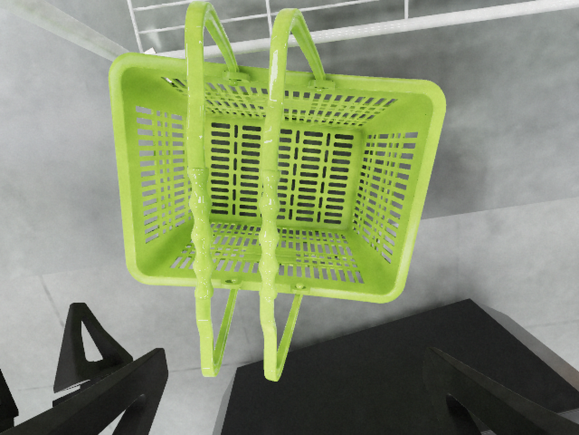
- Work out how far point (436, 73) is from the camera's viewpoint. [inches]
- approximately 16.4 in
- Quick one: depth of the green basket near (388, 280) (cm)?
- approximately 33.2 cm
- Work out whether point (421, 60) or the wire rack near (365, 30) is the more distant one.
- point (421, 60)
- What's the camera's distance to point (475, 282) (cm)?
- approximately 51.9 cm
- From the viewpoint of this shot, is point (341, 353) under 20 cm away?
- no
